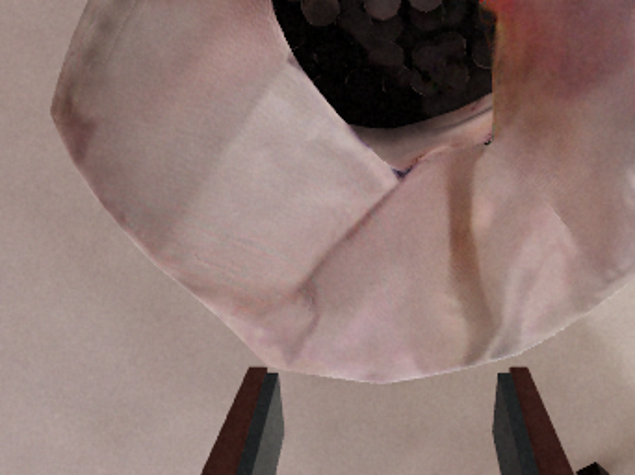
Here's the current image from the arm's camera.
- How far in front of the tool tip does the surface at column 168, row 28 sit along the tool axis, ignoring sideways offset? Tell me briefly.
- Still 192 mm.
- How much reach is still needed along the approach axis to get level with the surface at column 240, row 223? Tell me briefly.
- That'd be 181 mm.
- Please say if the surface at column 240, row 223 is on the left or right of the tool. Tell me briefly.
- I'm going with left.
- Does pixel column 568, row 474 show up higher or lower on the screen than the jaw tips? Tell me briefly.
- Pixel column 568, row 474 is lower in the photo.
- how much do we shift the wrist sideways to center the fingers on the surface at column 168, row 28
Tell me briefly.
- Close to 109 mm to the left.
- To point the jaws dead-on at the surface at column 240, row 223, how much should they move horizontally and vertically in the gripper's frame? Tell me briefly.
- Shift 82 mm to the left and 39 mm down.
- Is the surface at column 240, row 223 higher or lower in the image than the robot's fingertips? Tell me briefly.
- The surface at column 240, row 223 is higher in the image.
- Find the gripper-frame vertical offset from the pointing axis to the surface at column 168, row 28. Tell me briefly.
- 62 mm up.
